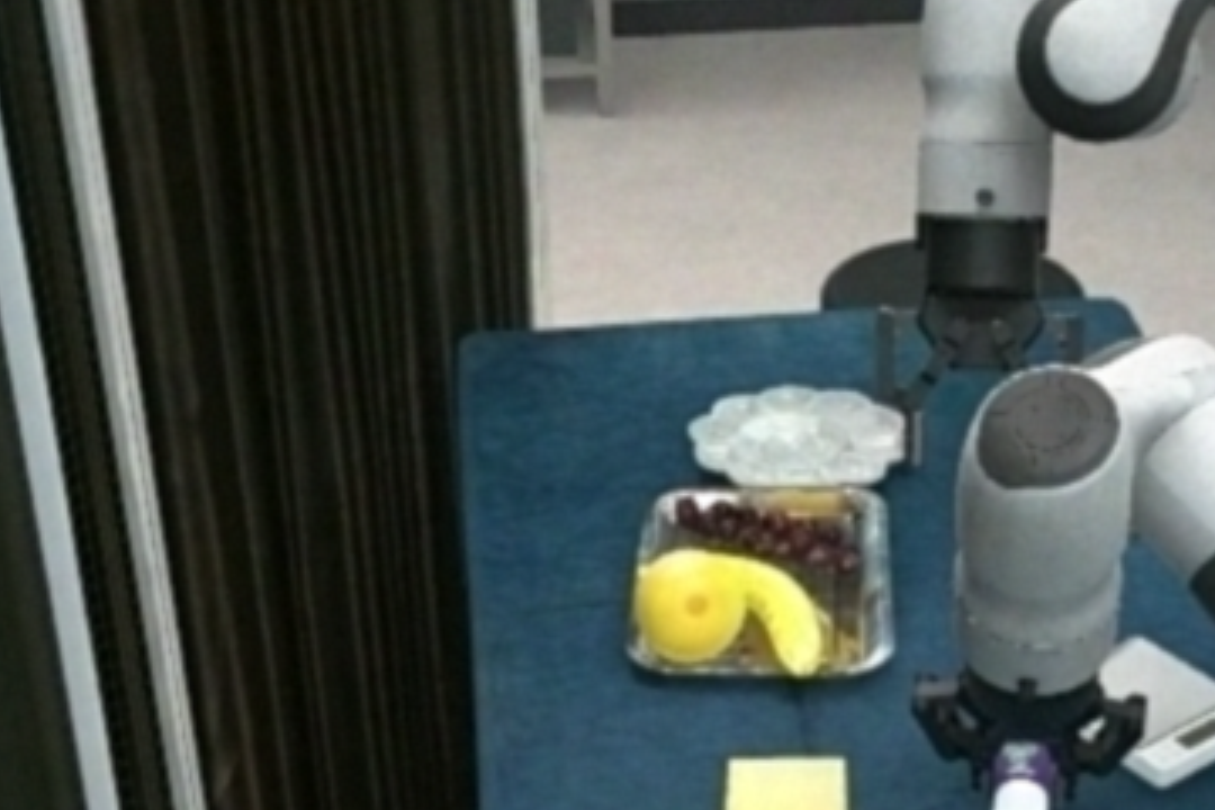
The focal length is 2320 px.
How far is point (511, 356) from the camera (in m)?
2.054
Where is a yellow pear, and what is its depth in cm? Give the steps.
Pixel: (700, 605)
Edge pixels: (690, 550), (690, 661)
Size in pixels = 661 - 550 = 111 px
Physical size: about 7.7 cm
Depth = focal length * physical size / size in pixels = 2320 * 7.7 / 111 = 160.9 cm
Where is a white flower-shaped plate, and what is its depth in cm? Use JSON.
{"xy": [757, 453], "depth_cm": 189.6}
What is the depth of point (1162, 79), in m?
1.372
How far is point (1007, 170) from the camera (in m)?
1.476
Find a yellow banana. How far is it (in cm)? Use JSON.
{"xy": [801, 656], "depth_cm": 158.2}
